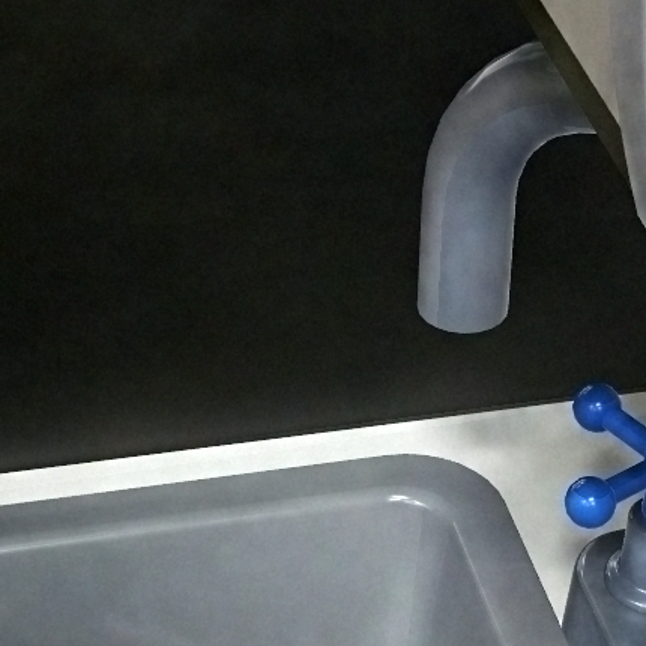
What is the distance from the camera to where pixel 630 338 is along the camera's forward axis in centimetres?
64.5

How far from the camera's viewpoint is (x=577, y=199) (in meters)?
0.615

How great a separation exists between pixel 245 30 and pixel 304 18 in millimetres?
14

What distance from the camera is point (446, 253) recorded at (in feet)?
1.628

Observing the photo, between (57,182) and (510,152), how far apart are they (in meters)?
0.142

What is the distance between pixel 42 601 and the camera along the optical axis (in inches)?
23.83

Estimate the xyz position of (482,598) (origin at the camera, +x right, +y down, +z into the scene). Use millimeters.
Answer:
(38, 66, 585)

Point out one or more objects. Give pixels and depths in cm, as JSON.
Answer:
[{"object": "tap spout", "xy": [458, 295], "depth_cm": 50.1}]

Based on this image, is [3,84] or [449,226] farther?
[3,84]

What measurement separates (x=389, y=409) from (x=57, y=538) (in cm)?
9.6

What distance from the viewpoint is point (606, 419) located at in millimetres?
550

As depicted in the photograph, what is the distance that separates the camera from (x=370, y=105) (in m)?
0.586

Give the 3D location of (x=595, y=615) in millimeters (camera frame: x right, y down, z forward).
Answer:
(62, 66, 553)

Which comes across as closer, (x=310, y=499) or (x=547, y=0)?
(x=547, y=0)

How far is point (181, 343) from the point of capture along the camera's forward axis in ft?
2.011

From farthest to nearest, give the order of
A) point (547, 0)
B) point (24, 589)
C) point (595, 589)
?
1. point (24, 589)
2. point (595, 589)
3. point (547, 0)

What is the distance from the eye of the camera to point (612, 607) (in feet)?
1.813

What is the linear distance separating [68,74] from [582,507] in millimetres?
155
